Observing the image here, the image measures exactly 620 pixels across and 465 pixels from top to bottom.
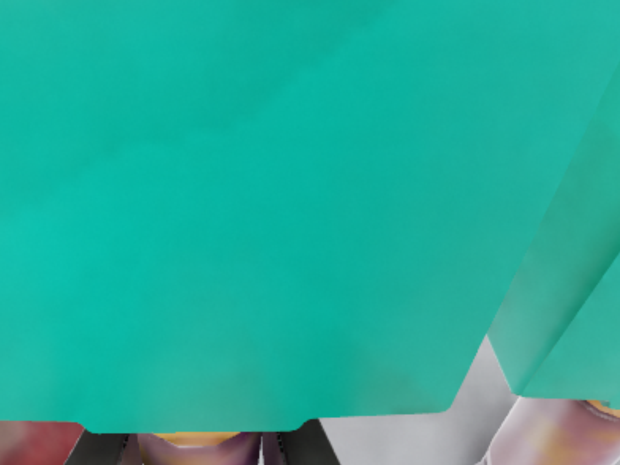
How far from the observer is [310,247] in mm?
43

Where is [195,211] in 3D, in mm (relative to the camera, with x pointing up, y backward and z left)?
(2, -39, 8)

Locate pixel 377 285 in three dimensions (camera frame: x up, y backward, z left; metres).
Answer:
(-0.004, -0.048, -0.005)

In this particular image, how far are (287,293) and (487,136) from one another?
0.02m

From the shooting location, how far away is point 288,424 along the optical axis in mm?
65

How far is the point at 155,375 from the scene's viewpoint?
0.179ft

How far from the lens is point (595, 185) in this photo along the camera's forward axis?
7.8 centimetres

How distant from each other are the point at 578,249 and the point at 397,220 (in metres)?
0.05

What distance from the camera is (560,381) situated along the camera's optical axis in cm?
9.7

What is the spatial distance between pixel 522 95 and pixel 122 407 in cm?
4.8

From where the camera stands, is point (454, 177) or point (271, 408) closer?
point (454, 177)

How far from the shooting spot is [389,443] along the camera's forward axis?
0.18 metres

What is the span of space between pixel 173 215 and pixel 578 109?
28mm

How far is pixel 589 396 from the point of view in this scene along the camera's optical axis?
10.1cm

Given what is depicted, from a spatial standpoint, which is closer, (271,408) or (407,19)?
(407,19)

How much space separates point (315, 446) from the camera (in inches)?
3.19

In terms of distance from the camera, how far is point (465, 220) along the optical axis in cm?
4.3

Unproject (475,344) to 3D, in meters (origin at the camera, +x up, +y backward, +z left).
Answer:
(-0.010, -0.056, -0.015)

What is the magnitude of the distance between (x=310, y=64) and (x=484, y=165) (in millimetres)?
15

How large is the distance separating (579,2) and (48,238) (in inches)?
1.48
